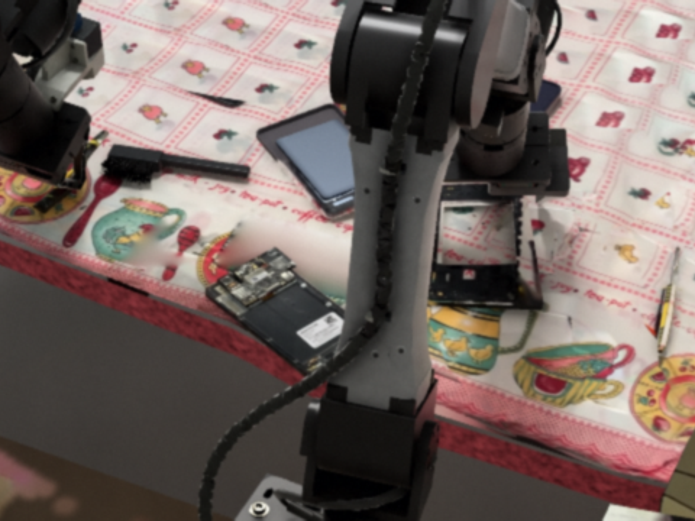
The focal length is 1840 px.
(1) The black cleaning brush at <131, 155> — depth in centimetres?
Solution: roughly 167 cm
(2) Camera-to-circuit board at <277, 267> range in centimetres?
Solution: roughly 156 cm
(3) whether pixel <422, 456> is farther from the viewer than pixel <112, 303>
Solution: nope
